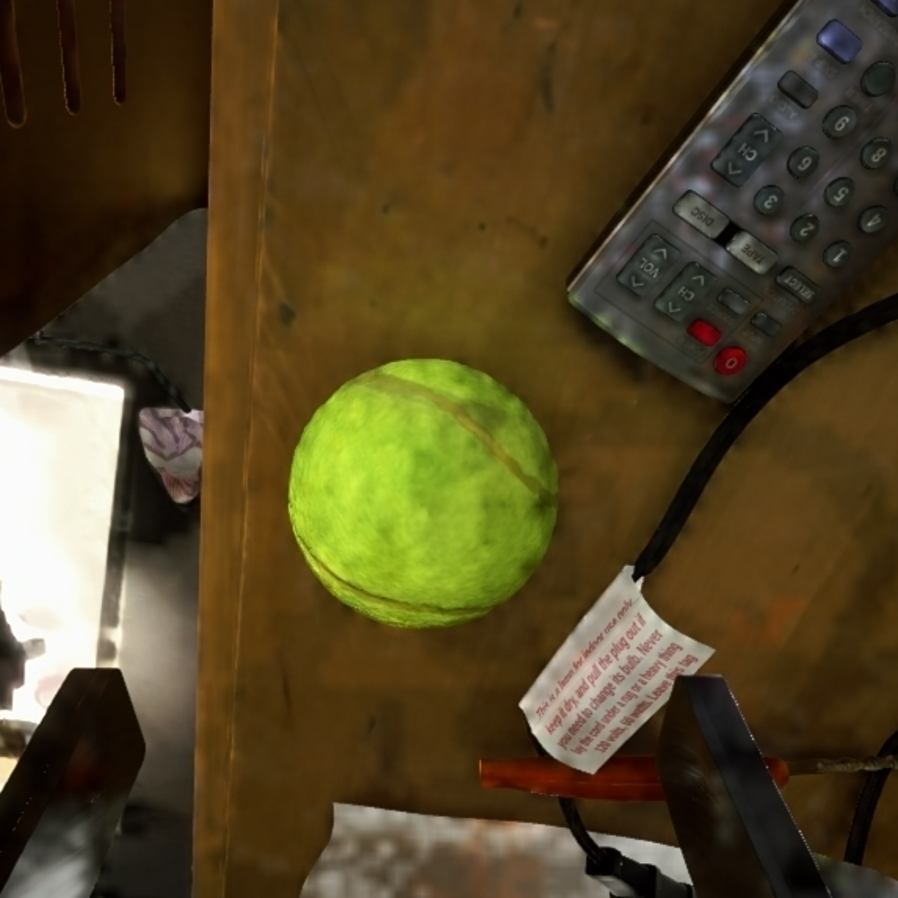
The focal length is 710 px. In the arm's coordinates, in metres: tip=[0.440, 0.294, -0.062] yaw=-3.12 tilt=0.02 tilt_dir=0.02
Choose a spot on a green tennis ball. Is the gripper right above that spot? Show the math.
Green tennis ball: at (392, 525)
Going straight down, the gripper lands at: (403, 575)
Error right in the picture ≈ -0.003 m
Error up in the picture ≈ 0.011 m
Picture right, in the arm's axes = (cos(yaw), sin(yaw)) = (cos(-3.12), sin(-3.12)) = (-1.000, -0.022)
Picture up, in the arm's axes = (-sin(yaw), cos(yaw)) = (0.022, -1.000)
Move = error right × picture right + error up × picture up = -0.003 × (-1.000, -0.022) + 0.011 × (0.022, -1.000) = (0.003, -0.011) m
Target = tip + move = (0.440, 0.294) + (0.003, -0.011) = (0.443, 0.283) m
Distance to move = √(0.003² + (-0.011)²) = 0.011 m
Lined up (within 0.02 m)? 0.011 < 0.02, so yes
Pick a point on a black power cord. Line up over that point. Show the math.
Black power cord: at (566, 724)
Going straight down, the gripper lands at: (403, 575)
Error right in the picture ≈ 0.048 m
Error up in the picture ≈ -0.093 m
Picture right, in the arm's axes = (cos(yaw), sin(yaw)) = (cos(-3.12), sin(-3.12)) = (-1.000, -0.022)
Picture up, in the arm's axes = (-sin(yaw), cos(yaw)) = (0.022, -1.000)
Move = error right × picture right + error up × picture up = 0.048 × (-1.000, -0.022) + (-0.093) × (0.022, -1.000) = (-0.050, 0.092) m
Target = tip + move = (0.440, 0.294) + (-0.050, 0.092) = (0.390, 0.386) m
Distance to move = √((-0.050)² + 0.092²) = 0.105 m
Lined up to begin with (within 0.02 m)? 0.105 ≥ 0.02, so no
